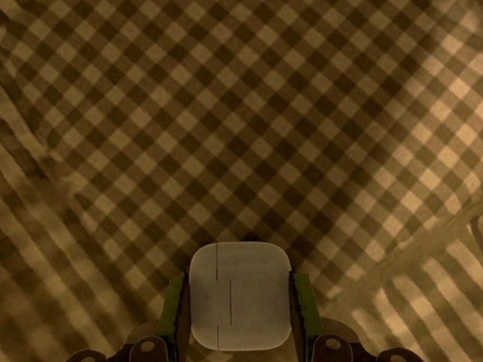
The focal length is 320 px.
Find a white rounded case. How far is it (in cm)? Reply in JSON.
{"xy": [235, 311], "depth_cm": 14.5}
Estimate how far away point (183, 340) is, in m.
0.13
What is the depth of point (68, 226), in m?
0.18
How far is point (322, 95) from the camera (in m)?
0.19
